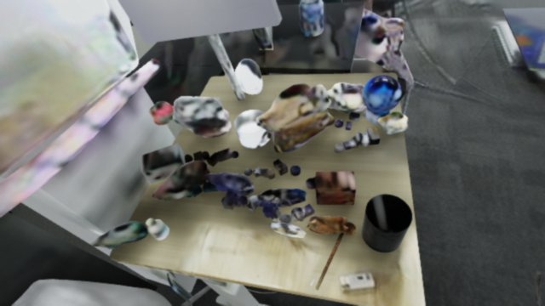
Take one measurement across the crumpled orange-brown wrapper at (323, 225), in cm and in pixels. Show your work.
Real size ≈ 7.4 cm
Edges: (308, 225), (344, 225)
Size in pixels = 344 - 308 = 36 px
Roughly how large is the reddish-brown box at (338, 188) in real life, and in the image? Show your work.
Real size ≈ 8.2 cm
Edges: (315, 188), (355, 188)
Size in pixels = 355 - 315 = 40 px
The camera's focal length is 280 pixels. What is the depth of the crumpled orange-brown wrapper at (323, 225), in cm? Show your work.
Distance = focal length · real size / size in pixels = 280 · 7.4 / 36 = 57.6 cm
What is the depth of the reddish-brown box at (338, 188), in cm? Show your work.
Distance = focal length · real size / size in pixels = 280 · 8.2 / 40 = 57.4 cm
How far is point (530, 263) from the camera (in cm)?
116.4
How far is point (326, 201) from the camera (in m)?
0.609
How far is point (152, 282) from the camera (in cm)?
137.3
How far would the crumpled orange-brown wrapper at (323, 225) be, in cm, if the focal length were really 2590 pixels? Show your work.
Distance = focal length · real size / size in pixels = 2590 · 7.4 / 36 = 532.4 cm
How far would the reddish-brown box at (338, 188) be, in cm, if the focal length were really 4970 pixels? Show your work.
Distance = focal length · real size / size in pixels = 4970 · 8.2 / 40 = 1018.9 cm
